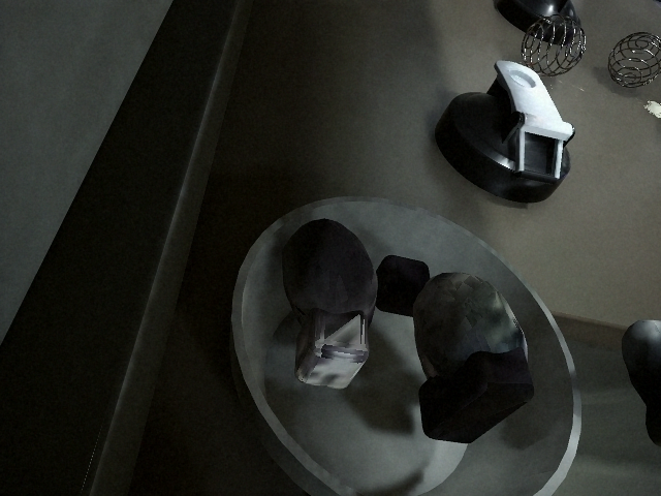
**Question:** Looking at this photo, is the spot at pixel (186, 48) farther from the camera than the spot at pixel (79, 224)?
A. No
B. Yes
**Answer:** B. Yes

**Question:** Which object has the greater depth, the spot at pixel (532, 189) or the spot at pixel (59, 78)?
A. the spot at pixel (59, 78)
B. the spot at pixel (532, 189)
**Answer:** B. the spot at pixel (532, 189)

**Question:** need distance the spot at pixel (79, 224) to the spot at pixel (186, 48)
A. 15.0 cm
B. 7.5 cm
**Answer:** B. 7.5 cm

